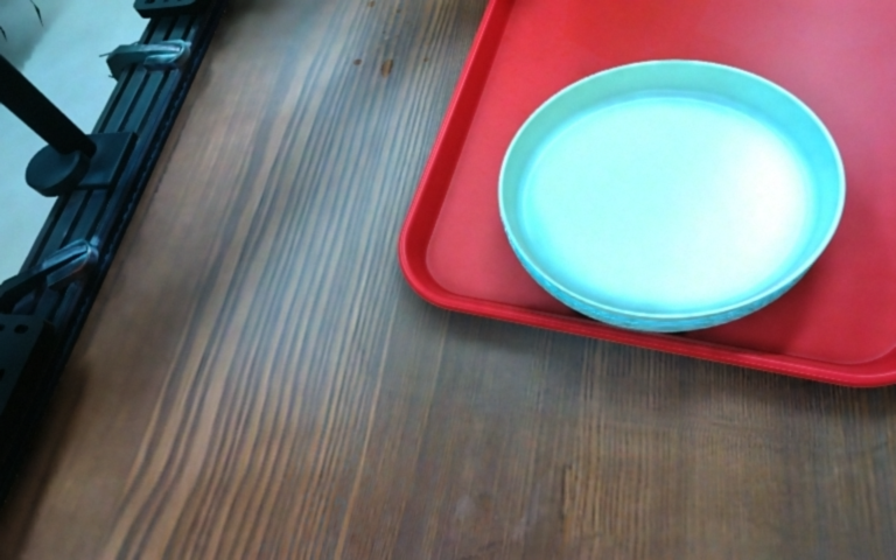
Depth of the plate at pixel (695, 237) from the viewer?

34.2 cm

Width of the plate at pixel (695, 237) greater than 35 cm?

no

